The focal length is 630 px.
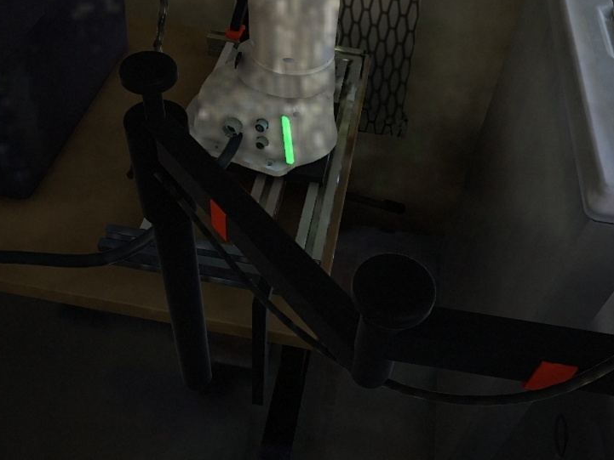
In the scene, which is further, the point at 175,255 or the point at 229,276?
the point at 229,276

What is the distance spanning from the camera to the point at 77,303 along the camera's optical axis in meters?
0.785

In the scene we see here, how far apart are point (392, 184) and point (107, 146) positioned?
93.9 cm

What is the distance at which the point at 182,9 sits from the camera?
142.4 centimetres

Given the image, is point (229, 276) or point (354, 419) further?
point (354, 419)

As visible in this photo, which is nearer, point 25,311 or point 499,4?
point 499,4

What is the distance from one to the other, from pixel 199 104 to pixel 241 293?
0.885ft

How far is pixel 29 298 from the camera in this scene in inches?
63.94

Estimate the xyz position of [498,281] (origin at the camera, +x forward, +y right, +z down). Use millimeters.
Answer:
(1066, 325, 87)

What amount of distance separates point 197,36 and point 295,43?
46.3 centimetres

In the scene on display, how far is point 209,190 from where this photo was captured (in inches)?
13.74

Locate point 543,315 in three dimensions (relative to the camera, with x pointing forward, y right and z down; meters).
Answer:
(0.841, 0.317, 0.115)

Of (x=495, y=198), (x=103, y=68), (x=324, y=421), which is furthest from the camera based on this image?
(x=324, y=421)

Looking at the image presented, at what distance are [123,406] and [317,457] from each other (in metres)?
0.461

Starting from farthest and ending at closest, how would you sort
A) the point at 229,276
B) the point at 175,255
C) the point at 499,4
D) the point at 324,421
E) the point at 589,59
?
the point at 324,421 → the point at 499,4 → the point at 589,59 → the point at 229,276 → the point at 175,255

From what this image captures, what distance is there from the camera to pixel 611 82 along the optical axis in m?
0.805

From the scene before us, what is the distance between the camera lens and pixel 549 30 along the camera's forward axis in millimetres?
999

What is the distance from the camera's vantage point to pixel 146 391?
1.472 m

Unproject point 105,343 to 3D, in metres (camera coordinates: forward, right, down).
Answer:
(1.550, -0.499, 0.282)

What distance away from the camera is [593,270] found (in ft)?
2.492

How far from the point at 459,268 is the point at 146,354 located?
30.73 inches

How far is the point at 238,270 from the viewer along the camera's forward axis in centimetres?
36.6

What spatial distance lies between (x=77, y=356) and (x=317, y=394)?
0.588 m
